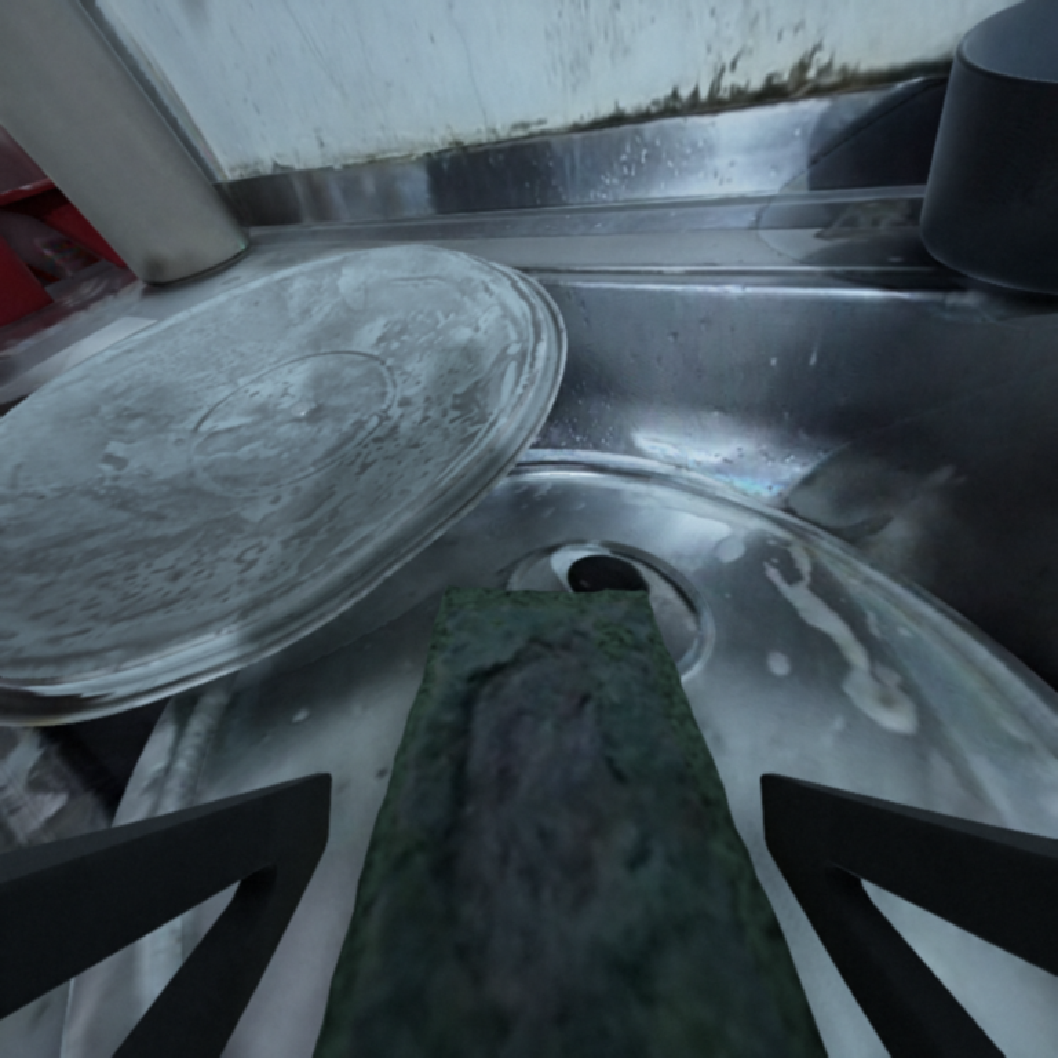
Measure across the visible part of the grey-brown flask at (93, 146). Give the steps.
True size ~ 10.5 cm
Edges: (50, 179), (152, 104)
Size in the image = sqrt((152 - 50)**2 + (179 - 104)**2) = 127 px
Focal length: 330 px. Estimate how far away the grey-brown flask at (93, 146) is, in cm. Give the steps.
Distance from the camera = focal length * true size / size in the image = 330 * 10.5 / 127 = 27.3 cm
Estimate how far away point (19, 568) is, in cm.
13.8
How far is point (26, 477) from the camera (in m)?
0.170
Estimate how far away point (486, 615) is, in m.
0.104
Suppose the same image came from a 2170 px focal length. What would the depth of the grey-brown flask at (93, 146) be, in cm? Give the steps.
Distance from the camera = focal length * true size / size in the image = 2170 * 10.5 / 127 = 179.4 cm
